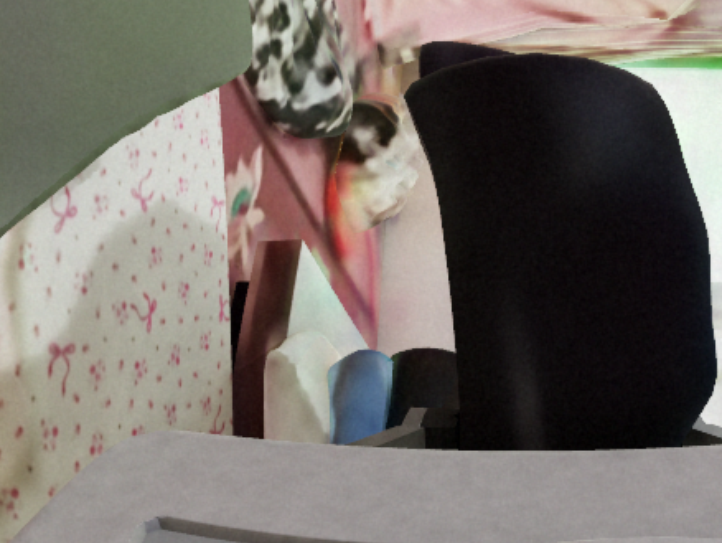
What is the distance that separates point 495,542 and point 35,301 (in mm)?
292

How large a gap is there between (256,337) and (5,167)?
0.437 metres

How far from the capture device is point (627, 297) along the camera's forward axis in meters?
0.122

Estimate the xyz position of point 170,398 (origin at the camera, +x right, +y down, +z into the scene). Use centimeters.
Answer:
(-13.9, 8.9, 42.7)

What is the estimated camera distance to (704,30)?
1.330 meters

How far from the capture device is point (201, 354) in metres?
0.475

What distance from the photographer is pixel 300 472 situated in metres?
0.116

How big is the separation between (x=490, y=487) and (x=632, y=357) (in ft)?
0.150

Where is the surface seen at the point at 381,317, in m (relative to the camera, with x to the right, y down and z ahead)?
(0.042, 0.094, 1.267)

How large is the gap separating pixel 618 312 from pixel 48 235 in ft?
0.983

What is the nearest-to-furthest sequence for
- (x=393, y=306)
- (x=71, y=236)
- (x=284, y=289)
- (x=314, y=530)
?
(x=314, y=530)
(x=71, y=236)
(x=284, y=289)
(x=393, y=306)

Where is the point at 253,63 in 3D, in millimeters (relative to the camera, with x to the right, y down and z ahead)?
(-131, -232, 676)

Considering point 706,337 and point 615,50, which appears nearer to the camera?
point 706,337

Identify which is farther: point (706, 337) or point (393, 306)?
point (393, 306)

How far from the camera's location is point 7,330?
282 millimetres

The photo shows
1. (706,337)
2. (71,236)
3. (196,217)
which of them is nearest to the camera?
(706,337)

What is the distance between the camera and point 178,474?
4.56 inches

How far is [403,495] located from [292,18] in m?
0.735

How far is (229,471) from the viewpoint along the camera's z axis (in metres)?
0.117

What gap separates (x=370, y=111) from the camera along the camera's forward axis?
1.055m

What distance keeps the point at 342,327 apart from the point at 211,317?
27.6 cm

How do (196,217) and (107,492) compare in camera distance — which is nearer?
(107,492)

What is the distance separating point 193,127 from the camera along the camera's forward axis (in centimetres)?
46.6
